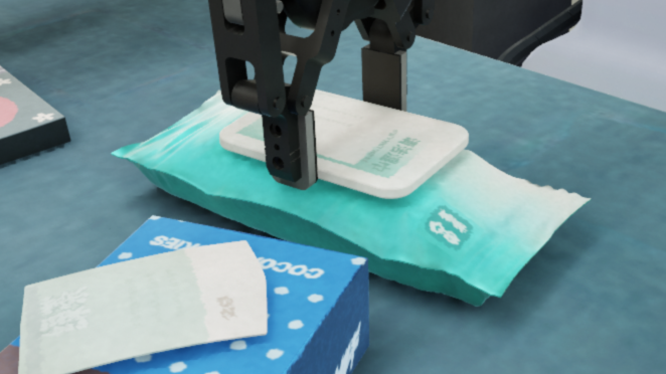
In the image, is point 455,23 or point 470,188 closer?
point 470,188

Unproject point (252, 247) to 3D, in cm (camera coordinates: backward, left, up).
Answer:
(-35.9, 3.2, -2.4)

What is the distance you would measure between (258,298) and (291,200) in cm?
9.5

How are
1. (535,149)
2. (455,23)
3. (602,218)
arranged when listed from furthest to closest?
(455,23) → (535,149) → (602,218)

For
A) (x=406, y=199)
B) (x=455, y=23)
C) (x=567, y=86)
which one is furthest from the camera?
(x=455, y=23)

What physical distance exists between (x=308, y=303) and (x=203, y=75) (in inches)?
13.05

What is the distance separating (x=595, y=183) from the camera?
477 mm

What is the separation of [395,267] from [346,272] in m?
0.06

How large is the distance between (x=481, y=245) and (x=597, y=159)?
14.6 centimetres

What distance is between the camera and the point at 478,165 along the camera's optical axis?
0.43m

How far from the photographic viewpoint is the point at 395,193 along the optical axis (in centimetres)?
39.0

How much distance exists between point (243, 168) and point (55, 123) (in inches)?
6.28

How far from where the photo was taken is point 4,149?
519mm

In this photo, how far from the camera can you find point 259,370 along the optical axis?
29.5 centimetres

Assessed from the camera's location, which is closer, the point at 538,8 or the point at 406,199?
the point at 406,199

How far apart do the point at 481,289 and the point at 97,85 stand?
350 millimetres

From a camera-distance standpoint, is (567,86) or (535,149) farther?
(567,86)

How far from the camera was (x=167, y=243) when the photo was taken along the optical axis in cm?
36.3

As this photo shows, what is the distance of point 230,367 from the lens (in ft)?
0.97

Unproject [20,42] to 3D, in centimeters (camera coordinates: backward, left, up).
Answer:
(-69.8, 23.9, 11.0)

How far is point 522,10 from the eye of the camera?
855mm

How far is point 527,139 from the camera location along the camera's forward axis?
1.717 feet

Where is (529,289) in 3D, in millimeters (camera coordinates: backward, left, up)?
(-401, -86, -44)
